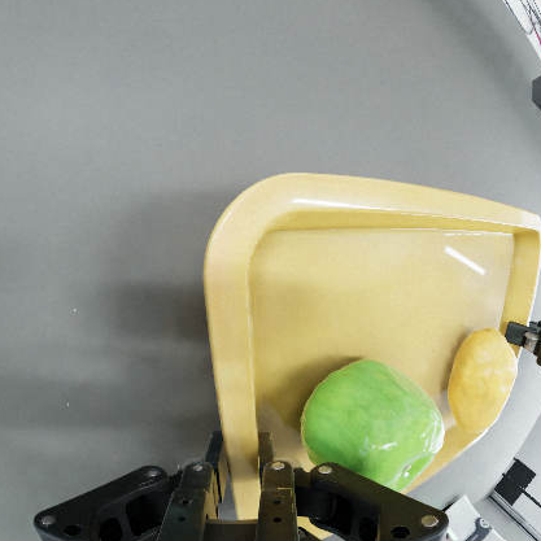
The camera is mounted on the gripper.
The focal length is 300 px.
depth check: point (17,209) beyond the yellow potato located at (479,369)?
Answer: no
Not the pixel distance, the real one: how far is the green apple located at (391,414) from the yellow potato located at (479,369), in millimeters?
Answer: 125
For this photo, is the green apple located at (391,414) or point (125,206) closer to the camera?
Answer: green apple located at (391,414)
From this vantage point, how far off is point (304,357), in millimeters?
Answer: 156
